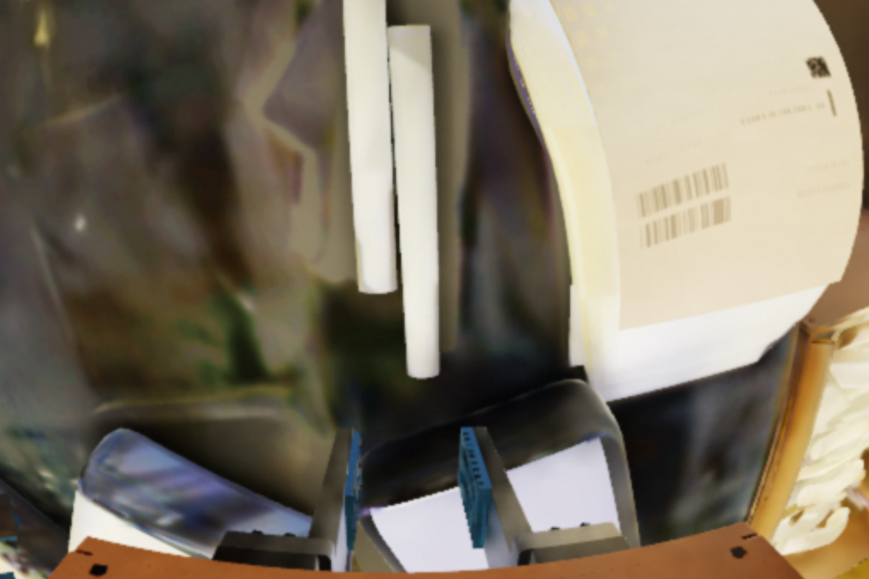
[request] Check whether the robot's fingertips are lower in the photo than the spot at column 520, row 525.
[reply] no
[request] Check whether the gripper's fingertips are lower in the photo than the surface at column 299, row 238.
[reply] yes
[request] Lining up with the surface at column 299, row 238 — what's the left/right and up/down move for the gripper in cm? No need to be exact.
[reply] left: 5 cm / up: 7 cm
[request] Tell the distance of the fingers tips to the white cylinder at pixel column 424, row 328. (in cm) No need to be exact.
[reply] approximately 6 cm
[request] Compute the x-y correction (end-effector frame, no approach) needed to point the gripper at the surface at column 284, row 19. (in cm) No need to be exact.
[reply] left: 5 cm / up: 17 cm
